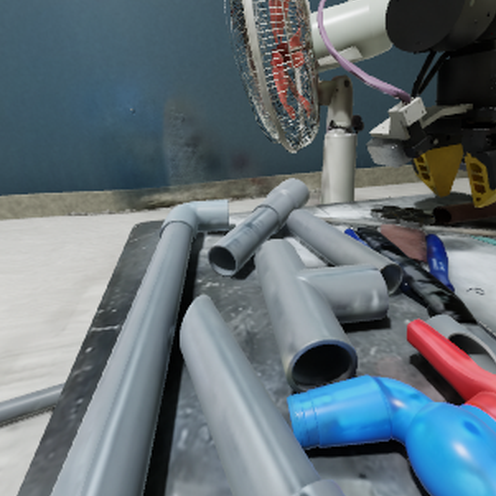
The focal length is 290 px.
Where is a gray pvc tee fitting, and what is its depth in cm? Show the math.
Pixel: (350, 299)
Edge pixels: (270, 320), (387, 288)
Apparent size = √((387 - 270)² + (320 - 288)²) = 121 px
True size ≈ 7.0 cm
Depth = focal length · true size / apparent size = 290 · 7.0 / 121 = 16.8 cm
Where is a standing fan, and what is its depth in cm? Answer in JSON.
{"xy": [341, 191], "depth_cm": 74.1}
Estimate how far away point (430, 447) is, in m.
0.092
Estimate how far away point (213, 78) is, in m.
1.150
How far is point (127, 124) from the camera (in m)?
1.111
